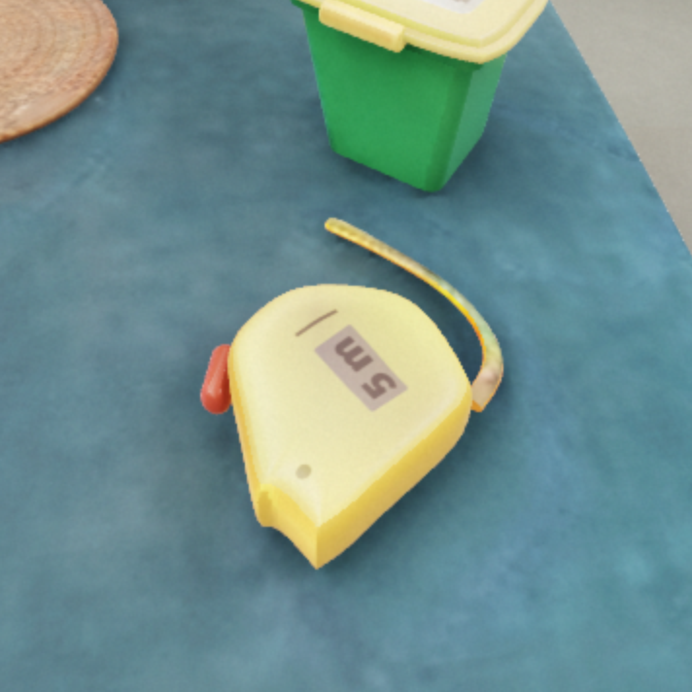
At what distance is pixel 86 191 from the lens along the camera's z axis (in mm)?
296

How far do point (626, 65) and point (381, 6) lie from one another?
5.381 ft

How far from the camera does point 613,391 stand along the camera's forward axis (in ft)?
0.806

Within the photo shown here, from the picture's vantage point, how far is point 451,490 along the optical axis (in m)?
0.224

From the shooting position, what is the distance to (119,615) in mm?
205

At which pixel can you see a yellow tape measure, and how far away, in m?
[356,364], 0.209 m

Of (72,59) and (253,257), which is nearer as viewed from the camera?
(253,257)

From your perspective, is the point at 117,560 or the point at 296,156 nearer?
the point at 117,560

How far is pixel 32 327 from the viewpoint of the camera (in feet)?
0.846

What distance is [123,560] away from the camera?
0.213 m

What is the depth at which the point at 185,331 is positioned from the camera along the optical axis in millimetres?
258

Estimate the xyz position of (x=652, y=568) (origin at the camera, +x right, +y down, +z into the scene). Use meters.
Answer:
(0.094, 0.068, 0.210)

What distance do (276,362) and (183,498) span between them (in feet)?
0.168

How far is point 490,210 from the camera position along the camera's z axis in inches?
11.69

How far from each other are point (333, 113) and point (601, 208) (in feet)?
0.410

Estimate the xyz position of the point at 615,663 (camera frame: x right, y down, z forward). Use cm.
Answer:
(7.6, 8.8, 19.6)

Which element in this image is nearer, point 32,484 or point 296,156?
point 32,484

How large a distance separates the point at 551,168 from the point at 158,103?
0.599ft
